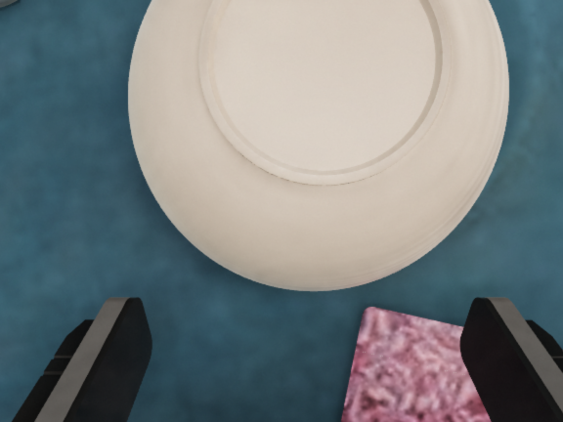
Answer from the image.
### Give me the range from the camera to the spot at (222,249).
93 millimeters

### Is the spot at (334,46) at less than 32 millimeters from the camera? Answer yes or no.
No

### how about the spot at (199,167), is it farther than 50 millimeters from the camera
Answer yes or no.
Yes

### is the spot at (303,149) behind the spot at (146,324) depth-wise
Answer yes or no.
No

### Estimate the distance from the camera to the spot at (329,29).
73 millimeters

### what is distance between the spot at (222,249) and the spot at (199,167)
23 millimeters

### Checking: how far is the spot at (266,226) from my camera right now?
81 millimeters

